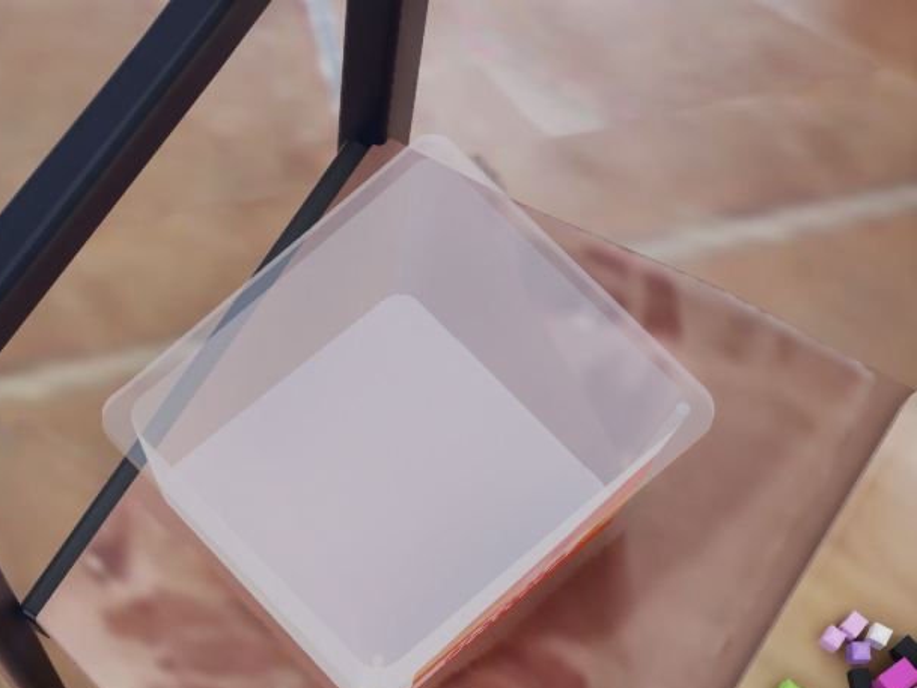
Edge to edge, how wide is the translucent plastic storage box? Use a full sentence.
Width-wise, the translucent plastic storage box comes in at 20.3cm.

